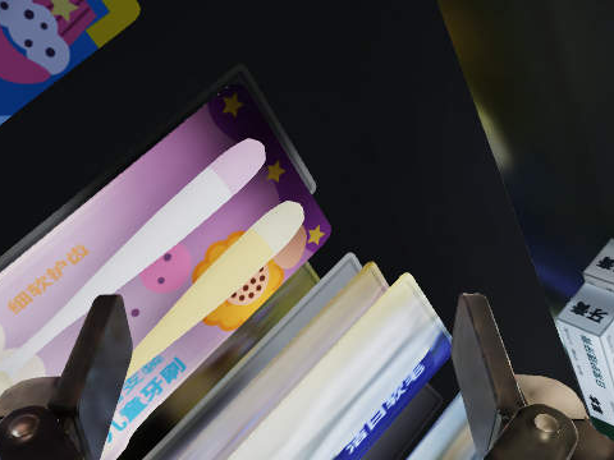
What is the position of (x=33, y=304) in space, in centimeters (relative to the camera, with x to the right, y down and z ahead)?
(-9.5, 2.6, 21.6)

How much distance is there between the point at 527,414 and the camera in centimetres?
11.9

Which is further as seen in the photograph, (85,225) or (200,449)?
(200,449)

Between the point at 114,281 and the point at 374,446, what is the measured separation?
244 millimetres

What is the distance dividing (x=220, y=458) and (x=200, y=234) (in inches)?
4.33

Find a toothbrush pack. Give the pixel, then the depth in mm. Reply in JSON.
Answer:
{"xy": [334, 423], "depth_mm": 284}

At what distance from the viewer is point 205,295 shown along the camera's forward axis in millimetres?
242

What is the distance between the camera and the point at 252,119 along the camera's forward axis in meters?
0.245

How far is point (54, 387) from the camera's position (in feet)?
0.437

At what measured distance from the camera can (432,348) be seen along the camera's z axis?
0.312m

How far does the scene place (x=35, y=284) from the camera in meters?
0.214

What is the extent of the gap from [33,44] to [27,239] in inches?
2.94

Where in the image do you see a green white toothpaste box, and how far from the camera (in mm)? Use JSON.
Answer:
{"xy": [589, 322], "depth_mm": 507}

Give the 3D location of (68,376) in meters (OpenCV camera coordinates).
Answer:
(-0.051, 0.031, 0.131)

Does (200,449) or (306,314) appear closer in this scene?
(200,449)

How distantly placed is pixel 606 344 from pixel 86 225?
441mm

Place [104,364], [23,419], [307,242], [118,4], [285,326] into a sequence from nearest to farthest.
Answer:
[23,419], [104,364], [118,4], [307,242], [285,326]

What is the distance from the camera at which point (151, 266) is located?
0.237 m

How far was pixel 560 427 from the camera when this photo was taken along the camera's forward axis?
0.116 metres
